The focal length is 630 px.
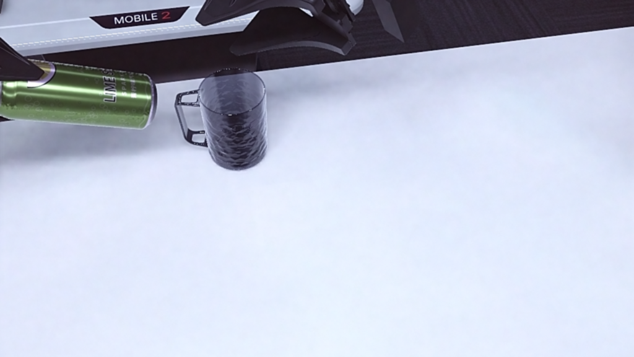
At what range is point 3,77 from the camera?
550mm

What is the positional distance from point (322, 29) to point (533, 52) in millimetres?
420

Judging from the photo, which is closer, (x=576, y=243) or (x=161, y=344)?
(x=161, y=344)

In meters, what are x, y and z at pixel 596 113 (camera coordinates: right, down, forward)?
(0.375, -0.088, 0.842)

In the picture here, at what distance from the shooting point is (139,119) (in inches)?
24.99

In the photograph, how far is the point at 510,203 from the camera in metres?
0.745

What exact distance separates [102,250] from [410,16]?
411mm

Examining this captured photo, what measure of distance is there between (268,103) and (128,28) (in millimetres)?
265

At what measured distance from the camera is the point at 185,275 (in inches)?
26.54

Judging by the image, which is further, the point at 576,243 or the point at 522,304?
the point at 576,243

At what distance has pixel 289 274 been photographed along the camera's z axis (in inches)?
26.71

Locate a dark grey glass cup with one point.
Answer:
(241, 110)

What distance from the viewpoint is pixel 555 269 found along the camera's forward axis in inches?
27.18

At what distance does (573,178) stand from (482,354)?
0.890 feet

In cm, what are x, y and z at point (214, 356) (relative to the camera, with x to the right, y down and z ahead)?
(-10.1, 17.5, 61.9)

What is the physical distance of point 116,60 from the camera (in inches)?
44.28

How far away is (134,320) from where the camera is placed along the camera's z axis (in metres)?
0.640

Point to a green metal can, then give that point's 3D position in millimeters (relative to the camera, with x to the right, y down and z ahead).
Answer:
(73, 85), at (-229, -88, 591)

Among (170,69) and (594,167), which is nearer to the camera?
(594,167)
